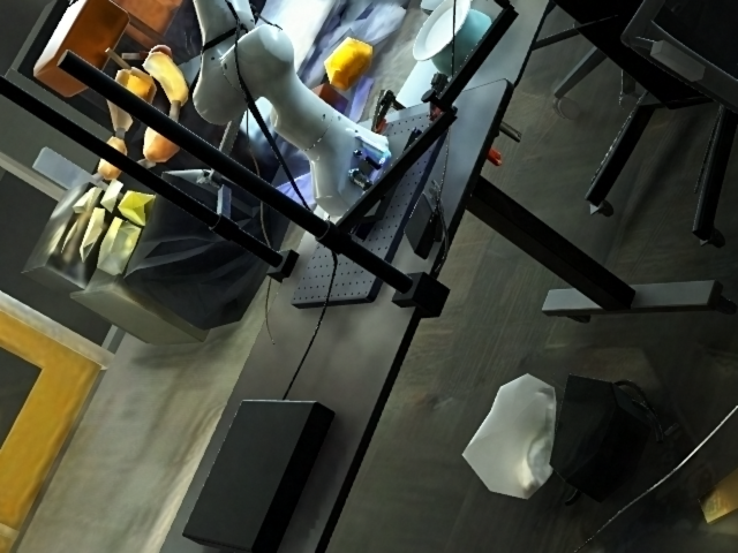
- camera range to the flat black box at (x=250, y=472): 2.47 m
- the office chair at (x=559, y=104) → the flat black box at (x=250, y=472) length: 1.87 m
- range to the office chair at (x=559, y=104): 3.91 m
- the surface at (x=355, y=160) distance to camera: 2.66 m
